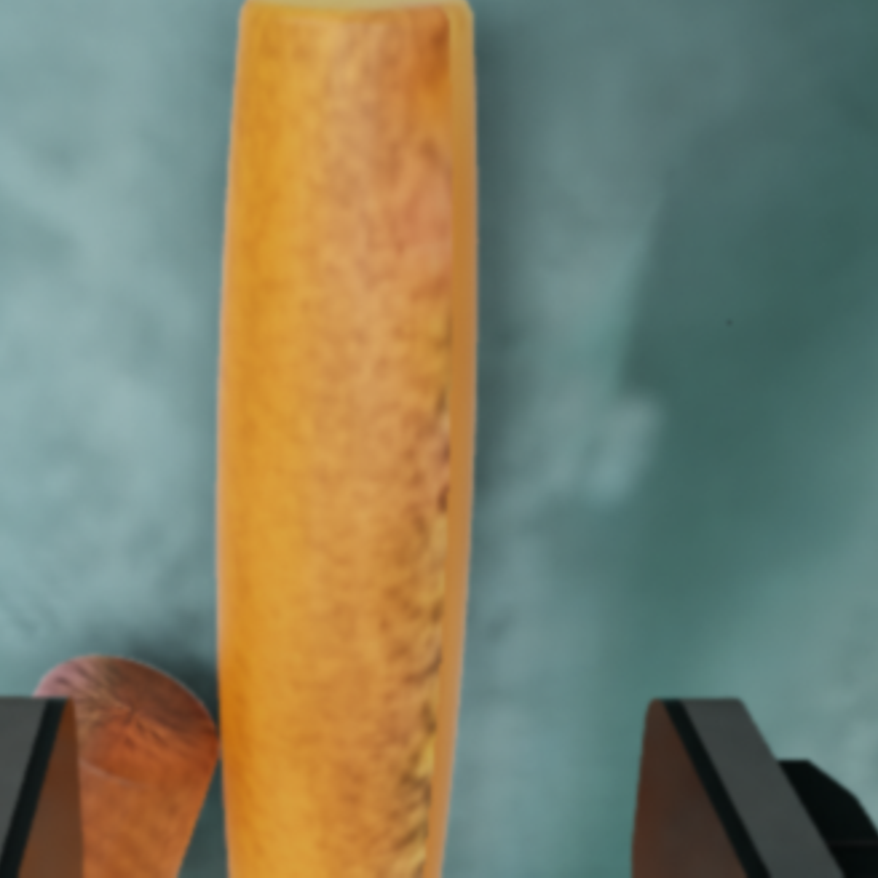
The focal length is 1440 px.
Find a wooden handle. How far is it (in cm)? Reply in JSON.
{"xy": [392, 129], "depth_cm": 13.7}
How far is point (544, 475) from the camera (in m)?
0.183
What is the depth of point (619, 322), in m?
0.176
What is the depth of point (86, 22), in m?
0.160
